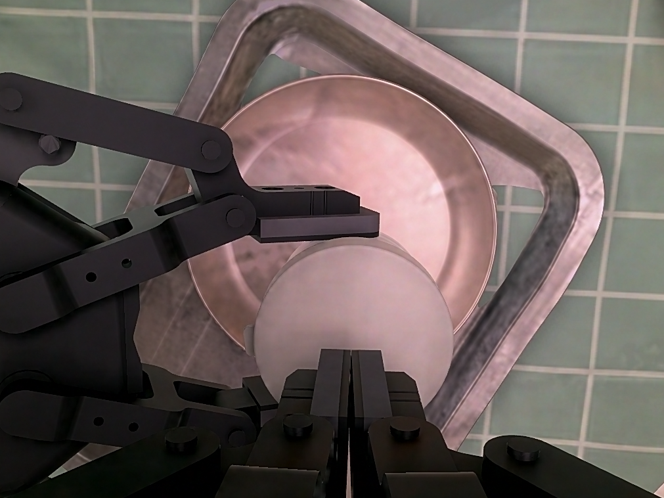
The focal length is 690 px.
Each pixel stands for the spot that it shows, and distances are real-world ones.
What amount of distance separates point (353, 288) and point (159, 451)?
82 millimetres

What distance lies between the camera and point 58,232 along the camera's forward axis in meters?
0.17

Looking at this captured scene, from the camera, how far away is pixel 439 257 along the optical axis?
316 millimetres

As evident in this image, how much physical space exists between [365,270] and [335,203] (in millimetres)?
29

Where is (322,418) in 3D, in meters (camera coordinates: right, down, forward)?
(-0.002, 0.029, 0.118)

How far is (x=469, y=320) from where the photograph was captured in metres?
0.33

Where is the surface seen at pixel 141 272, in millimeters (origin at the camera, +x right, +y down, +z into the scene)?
(-48, 6, 173)

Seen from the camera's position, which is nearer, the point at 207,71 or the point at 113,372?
the point at 113,372

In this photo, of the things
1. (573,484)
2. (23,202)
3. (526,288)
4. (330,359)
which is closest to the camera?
(573,484)

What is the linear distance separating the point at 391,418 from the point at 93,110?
0.340ft

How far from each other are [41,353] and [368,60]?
0.607 ft

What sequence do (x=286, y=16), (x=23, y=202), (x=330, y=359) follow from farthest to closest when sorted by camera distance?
1. (x=286, y=16)
2. (x=23, y=202)
3. (x=330, y=359)

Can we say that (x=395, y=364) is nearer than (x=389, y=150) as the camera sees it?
Yes

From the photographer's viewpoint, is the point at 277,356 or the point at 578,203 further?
the point at 578,203

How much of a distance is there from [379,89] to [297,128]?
4.1 cm

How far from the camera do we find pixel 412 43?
0.930 ft

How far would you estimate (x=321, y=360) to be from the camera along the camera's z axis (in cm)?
14.7

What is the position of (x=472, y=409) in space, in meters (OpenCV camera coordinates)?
(0.065, 0.074, 0.319)

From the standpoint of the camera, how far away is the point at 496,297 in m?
0.32

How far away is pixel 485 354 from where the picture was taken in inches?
12.44

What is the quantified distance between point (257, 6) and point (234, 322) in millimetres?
139

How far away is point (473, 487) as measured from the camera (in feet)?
0.29

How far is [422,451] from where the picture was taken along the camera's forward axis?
0.352 feet
